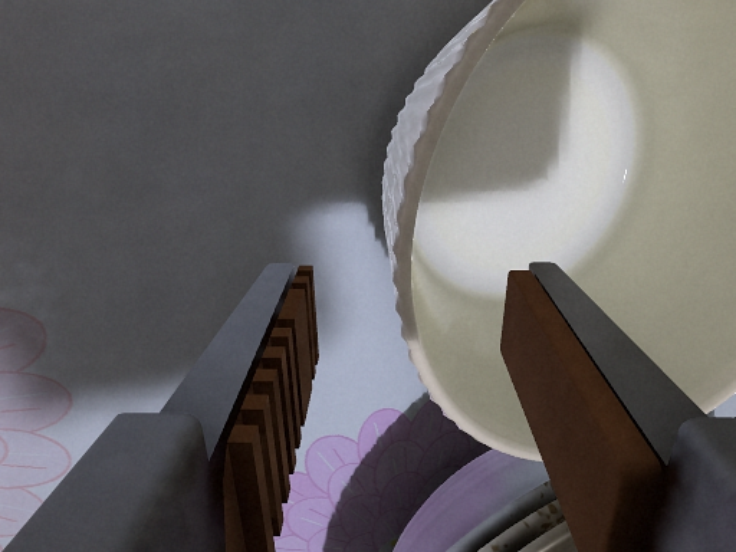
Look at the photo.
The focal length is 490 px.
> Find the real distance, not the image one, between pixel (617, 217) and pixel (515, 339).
around 4.3 in
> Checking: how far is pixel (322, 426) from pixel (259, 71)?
around 4.4 in
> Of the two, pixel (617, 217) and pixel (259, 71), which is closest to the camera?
pixel (259, 71)
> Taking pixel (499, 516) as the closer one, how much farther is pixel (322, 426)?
around 1.5 in
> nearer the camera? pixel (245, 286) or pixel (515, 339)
pixel (515, 339)
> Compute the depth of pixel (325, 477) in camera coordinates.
around 6.9 in
